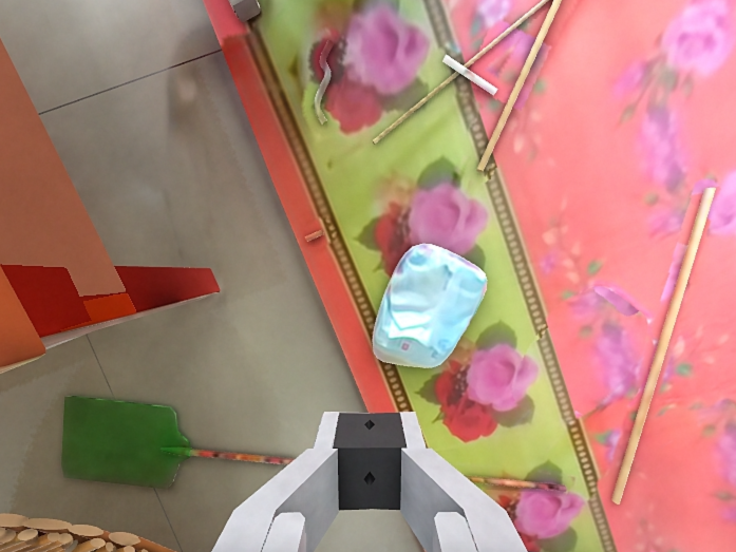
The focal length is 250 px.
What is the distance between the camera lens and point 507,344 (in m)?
0.351

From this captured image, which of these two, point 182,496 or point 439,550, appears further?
point 182,496

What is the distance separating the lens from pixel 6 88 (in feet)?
0.622

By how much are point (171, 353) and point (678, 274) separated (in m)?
0.711

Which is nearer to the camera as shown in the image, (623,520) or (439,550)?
(439,550)

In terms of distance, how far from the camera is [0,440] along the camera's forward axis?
367 mm

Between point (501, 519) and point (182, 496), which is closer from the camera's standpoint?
point (501, 519)

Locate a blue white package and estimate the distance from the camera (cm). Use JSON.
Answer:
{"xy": [437, 293], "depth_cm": 30.6}

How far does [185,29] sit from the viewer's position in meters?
0.323

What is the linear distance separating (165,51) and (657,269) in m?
0.702

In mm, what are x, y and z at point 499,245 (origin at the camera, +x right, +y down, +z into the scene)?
(178, -40, 340)

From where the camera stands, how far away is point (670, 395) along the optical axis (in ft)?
1.165

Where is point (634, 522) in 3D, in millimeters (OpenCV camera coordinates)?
(409, 380, 371)

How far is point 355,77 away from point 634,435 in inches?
24.64

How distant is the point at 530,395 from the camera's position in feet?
1.169

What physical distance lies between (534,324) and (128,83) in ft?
2.030

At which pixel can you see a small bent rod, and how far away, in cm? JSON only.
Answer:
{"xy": [323, 55], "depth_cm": 31.9}

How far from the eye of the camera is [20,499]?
375 mm

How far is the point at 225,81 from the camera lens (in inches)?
12.90

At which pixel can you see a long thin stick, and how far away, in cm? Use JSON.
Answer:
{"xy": [520, 79], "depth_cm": 31.5}
